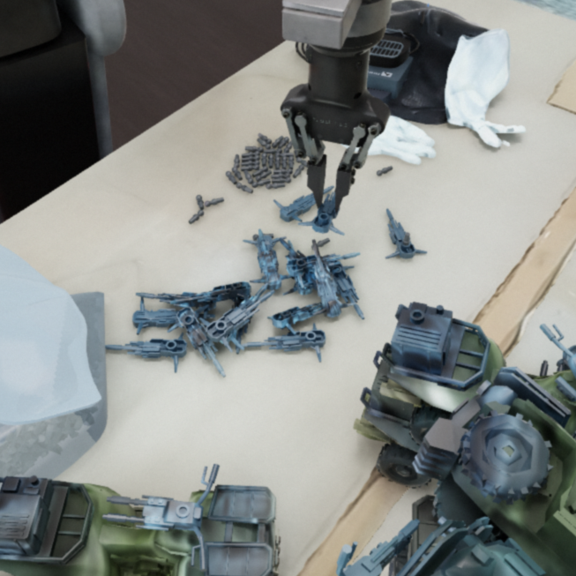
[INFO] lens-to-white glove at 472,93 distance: 0.929 m
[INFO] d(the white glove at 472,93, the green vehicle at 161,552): 0.707 m
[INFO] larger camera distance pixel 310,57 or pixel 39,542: Pixel 310,57
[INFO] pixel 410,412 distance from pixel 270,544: 0.140 m
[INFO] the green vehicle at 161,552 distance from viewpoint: 0.479 m
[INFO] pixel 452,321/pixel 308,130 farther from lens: Pixel 308,130
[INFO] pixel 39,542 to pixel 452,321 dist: 0.319 m
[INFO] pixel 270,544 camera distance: 0.486 m
